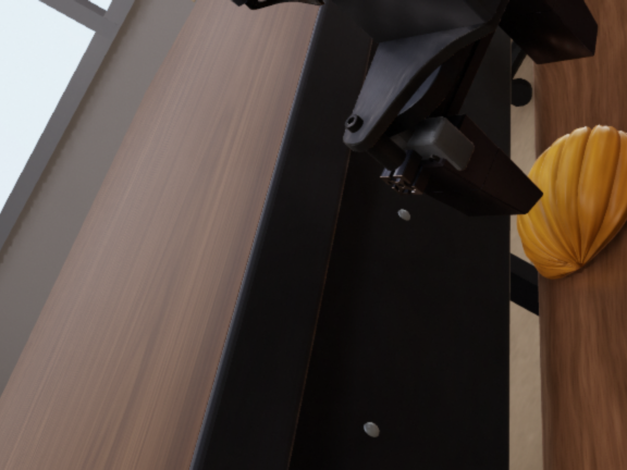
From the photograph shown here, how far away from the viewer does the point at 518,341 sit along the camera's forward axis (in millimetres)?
2305

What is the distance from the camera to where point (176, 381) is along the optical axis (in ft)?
1.31

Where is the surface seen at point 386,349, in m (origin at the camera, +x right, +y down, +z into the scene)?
(0.026, 0.041, 0.488)

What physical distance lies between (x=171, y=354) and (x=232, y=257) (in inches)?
1.59

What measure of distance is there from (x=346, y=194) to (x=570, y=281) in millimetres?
118

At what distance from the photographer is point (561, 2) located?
1.399 ft

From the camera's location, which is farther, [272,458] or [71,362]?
[71,362]

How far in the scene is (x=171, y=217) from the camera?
661 mm

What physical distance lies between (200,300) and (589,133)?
14.3 centimetres

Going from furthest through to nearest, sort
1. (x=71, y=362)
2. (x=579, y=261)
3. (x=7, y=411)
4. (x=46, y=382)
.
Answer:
(x=7, y=411)
(x=46, y=382)
(x=71, y=362)
(x=579, y=261)

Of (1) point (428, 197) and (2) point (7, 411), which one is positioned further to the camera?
(2) point (7, 411)

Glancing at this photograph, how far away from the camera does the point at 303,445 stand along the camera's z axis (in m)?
0.43

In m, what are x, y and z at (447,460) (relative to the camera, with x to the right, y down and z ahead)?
(0.045, 0.075, 0.460)

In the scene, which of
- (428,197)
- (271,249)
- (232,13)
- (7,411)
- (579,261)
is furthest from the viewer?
(7,411)

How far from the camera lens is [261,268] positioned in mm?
388

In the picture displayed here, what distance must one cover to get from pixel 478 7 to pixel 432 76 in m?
0.03

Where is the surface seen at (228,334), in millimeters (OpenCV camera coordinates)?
(-22, 26, 363)

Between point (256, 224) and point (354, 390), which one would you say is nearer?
point (256, 224)

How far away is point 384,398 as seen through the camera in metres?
0.47

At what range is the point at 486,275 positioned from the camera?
1.836ft

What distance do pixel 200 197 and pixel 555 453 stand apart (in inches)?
9.00

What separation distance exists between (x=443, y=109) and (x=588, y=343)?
0.285 feet

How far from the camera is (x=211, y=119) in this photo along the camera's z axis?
0.72 meters
